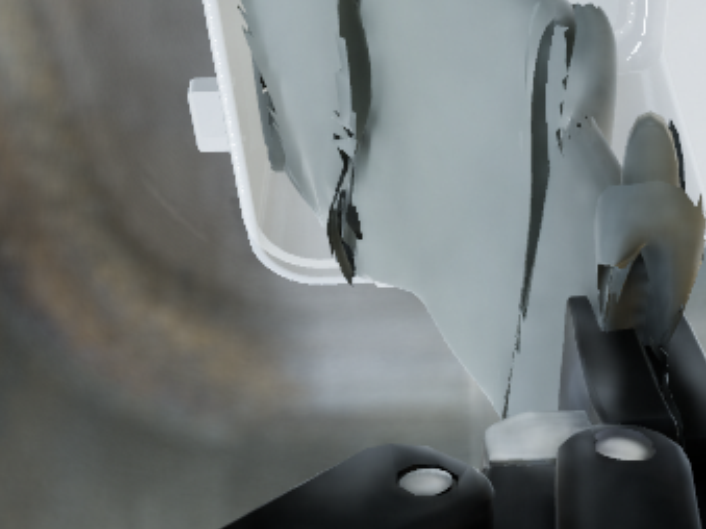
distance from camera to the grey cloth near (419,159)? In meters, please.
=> 0.303
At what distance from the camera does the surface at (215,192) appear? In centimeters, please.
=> 46.4
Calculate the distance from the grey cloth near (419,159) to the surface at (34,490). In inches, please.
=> 8.0
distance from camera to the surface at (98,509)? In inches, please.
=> 18.1
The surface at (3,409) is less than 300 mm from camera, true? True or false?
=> False.
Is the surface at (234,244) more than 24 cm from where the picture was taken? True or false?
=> True.
